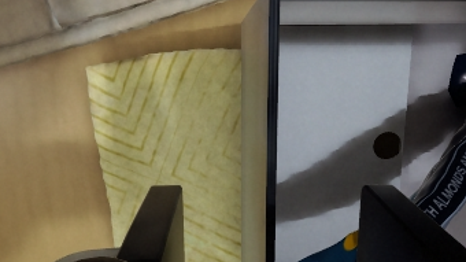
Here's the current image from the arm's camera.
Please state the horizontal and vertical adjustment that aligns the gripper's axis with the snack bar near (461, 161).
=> Right: 7.1 centimetres / up: 0.2 centimetres
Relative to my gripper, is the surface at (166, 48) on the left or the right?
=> Left
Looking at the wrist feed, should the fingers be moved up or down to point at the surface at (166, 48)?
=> Up
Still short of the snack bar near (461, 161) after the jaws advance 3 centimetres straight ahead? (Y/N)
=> Y
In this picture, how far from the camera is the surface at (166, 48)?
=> About 19.3 centimetres
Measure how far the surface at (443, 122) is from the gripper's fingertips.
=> About 13.1 centimetres
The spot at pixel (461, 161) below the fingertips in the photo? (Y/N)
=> N
